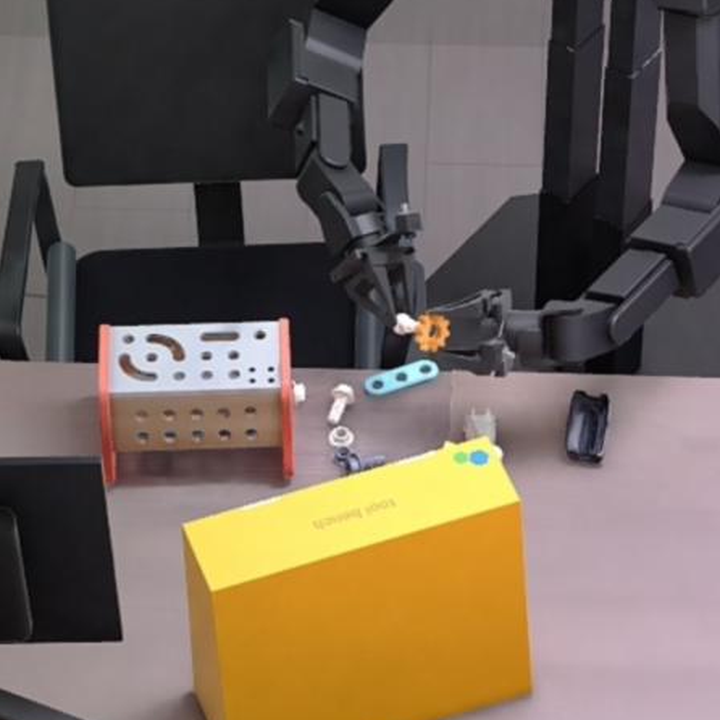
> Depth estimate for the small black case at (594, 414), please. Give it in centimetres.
approximately 463 centimetres
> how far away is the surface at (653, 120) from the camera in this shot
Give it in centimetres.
approximately 498 centimetres
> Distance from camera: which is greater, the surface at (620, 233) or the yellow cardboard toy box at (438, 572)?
the surface at (620, 233)
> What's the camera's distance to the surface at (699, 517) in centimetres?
approximately 451 centimetres
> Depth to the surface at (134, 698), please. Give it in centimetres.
approximately 431 centimetres
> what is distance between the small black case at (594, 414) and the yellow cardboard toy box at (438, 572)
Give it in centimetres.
approximately 57 centimetres
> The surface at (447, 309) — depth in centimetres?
approximately 447 centimetres
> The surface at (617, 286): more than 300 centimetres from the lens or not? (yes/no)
yes
